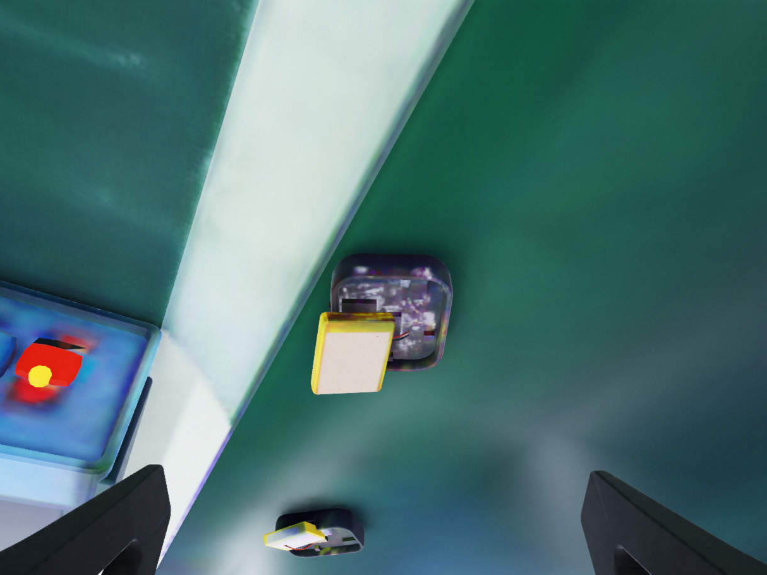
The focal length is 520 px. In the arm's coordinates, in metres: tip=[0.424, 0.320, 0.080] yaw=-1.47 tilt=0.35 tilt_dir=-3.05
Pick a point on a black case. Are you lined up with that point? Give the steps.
Black case: at (295, 539)
Where the gripper would land: (374, 237)
Gap right in the picture: about -0.044 m
Gap up in the picture: about -0.204 m
Picture right, in the arm's axes = (cos(yaw), sin(yaw)) = (cos(-1.47), sin(-1.47)) = (0.101, -0.995)
Picture up, in the arm's axes = (-sin(yaw), cos(yaw)) = (0.995, 0.101)
Move = gap right * picture right + gap up * picture up = -0.044 * (0.101, -0.995) + (-0.204) * (0.995, 0.101) = (-0.207, 0.023) m
New position = tip + move = (0.424, 0.320) + (-0.207, 0.023) = (0.217, 0.343) m
Length of the move = sqrt((-0.207)^2 + 0.023^2) = 0.208 m
Lined up (within 0.02 m)? 0.208 >= 0.02, so no
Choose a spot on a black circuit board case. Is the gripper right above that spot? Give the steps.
Black circuit board case: at (368, 338)
Where the gripper would land: (374, 237)
Gap right in the picture: about -0.002 m
Gap up in the picture: about -0.031 m
Picture right, in the arm's axes = (cos(yaw), sin(yaw)) = (cos(-1.47), sin(-1.47)) = (0.101, -0.995)
Picture up, in the arm's axes = (-sin(yaw), cos(yaw)) = (0.995, 0.101)
Move = gap right * picture right + gap up * picture up = -0.002 * (0.101, -0.995) + (-0.031) * (0.995, 0.101) = (-0.031, -0.001) m
New position = tip + move = (0.424, 0.320) + (-0.031, -0.001) = (0.393, 0.319) m
Length of the move = sqrt((-0.031)^2 + (-0.001)^2) = 0.031 m
Lined up (within 0.02 m)? 0.031 >= 0.02, so no
